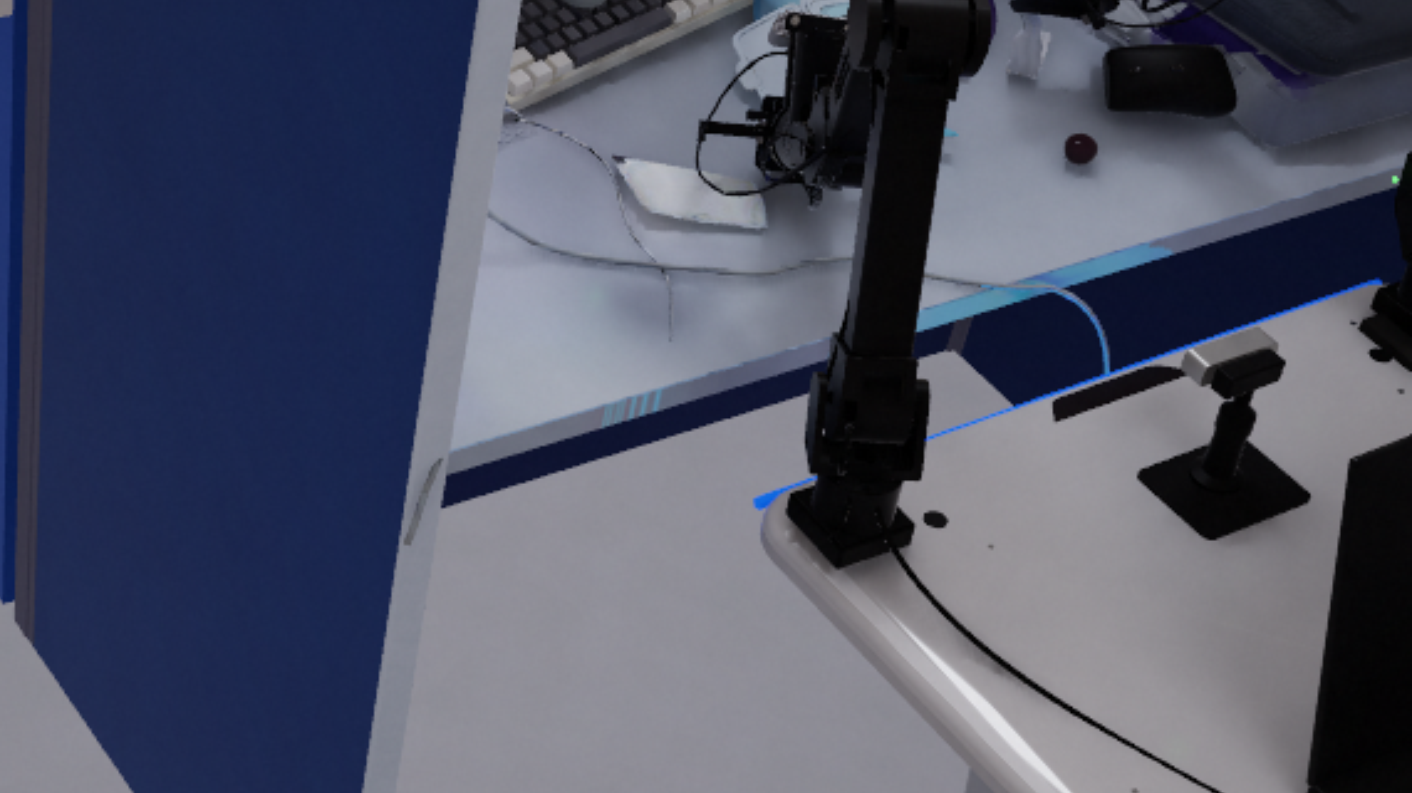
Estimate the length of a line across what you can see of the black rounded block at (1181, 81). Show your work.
Physical size ≈ 11.3 cm
Edge pixels: (1104, 81), (1233, 81)
Size in pixels = 1233 - 1104 = 129 px
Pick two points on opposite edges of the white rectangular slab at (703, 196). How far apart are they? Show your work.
Physical size ≈ 11.7 cm
Edge pixels: (627, 183), (765, 208)
Size in pixels = √((765 - 627)² + (208 - 183)²) = 140 px
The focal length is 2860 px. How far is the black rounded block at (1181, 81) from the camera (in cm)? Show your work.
Distance from the camera = focal length · physical size / size in pixels = 2860 · 11.3 / 129 = 250.5 cm
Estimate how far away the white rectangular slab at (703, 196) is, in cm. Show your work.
Distance from the camera = focal length · physical size / size in pixels = 2860 · 11.7 / 140 = 239.0 cm
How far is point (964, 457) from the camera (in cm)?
217.9
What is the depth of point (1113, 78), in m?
2.531
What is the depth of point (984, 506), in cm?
213.6
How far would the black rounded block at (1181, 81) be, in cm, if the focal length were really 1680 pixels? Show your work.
Distance from the camera = focal length · physical size / size in pixels = 1680 · 11.3 / 129 = 147.2 cm
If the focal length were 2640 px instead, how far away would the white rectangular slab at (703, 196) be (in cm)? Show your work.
Distance from the camera = focal length · physical size / size in pixels = 2640 · 11.7 / 140 = 220.6 cm
